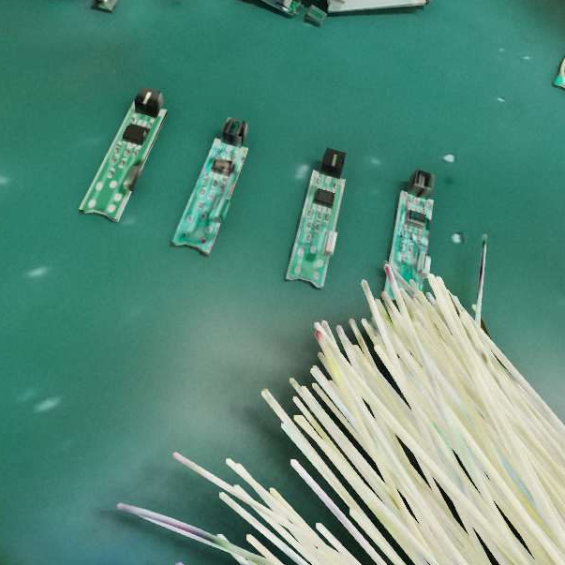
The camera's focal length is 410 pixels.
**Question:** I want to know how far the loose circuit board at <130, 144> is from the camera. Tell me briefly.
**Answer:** 3.9 inches.

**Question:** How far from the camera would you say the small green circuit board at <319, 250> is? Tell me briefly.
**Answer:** It's 3.7 inches away.

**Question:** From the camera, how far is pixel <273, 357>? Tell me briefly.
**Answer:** It's about 3.3 inches away.

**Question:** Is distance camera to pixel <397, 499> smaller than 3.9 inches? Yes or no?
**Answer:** yes

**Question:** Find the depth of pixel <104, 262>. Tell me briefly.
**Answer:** 3.4 inches.

